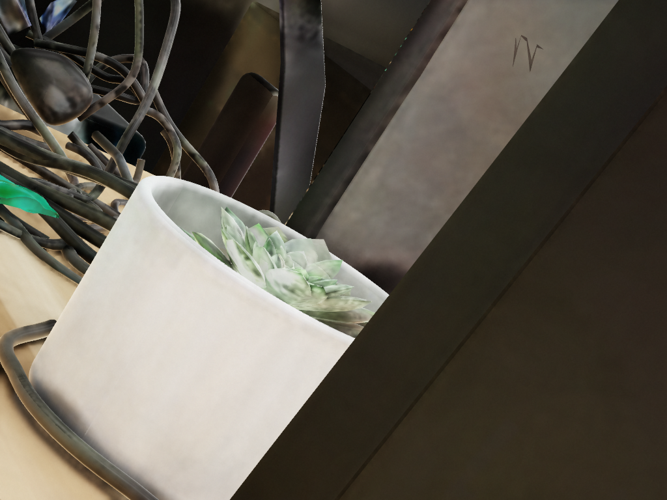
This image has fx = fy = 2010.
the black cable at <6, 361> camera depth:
46.6cm.
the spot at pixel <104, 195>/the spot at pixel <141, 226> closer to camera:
The spot at pixel <141, 226>.
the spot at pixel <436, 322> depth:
22.9cm.
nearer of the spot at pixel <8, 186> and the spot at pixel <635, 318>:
The spot at pixel <635, 318>.
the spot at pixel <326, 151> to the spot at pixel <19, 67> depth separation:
72.2cm.
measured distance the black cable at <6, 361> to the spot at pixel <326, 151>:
95.6cm.
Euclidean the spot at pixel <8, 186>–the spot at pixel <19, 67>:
19.7cm.
